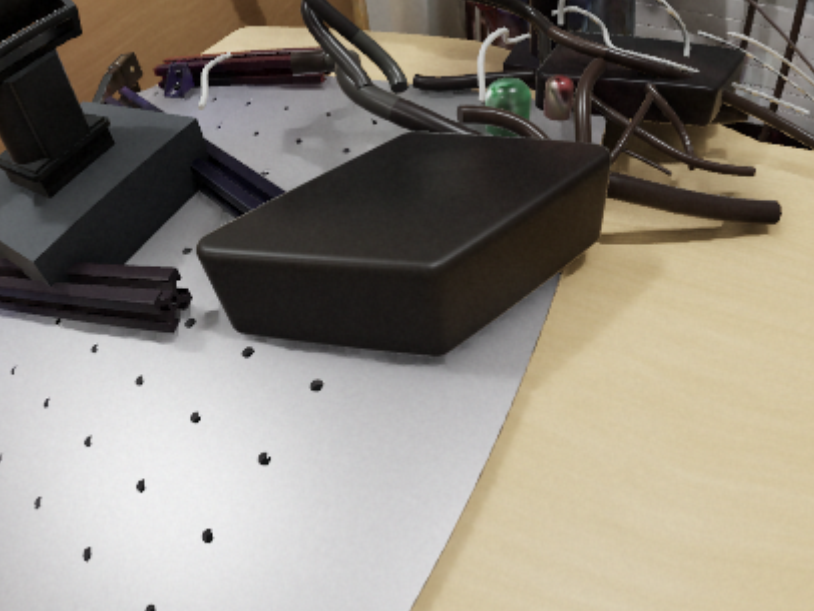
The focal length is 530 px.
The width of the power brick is 9.8 centimetres.
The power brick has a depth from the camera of 20.0 centimetres.
